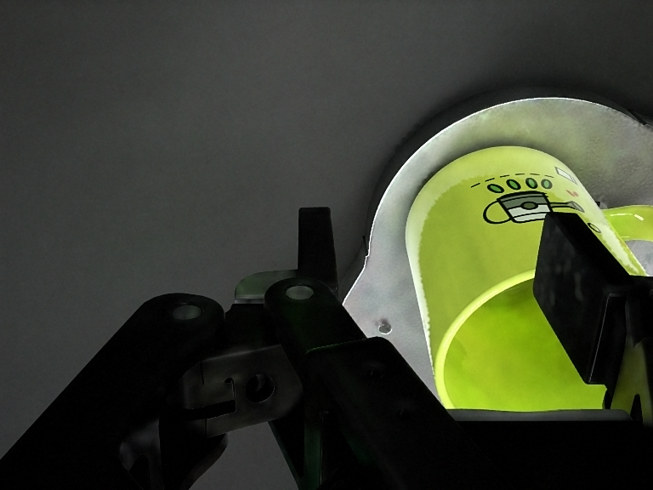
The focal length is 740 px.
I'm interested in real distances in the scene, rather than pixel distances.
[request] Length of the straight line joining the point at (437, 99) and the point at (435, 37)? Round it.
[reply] 0.03m.
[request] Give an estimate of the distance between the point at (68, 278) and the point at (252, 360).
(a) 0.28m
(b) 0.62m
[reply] (a)
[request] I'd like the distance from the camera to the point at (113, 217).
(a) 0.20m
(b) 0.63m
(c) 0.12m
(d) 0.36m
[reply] (d)
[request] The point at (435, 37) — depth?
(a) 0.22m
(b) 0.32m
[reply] (b)
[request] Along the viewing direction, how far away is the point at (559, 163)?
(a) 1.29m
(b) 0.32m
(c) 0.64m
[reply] (b)
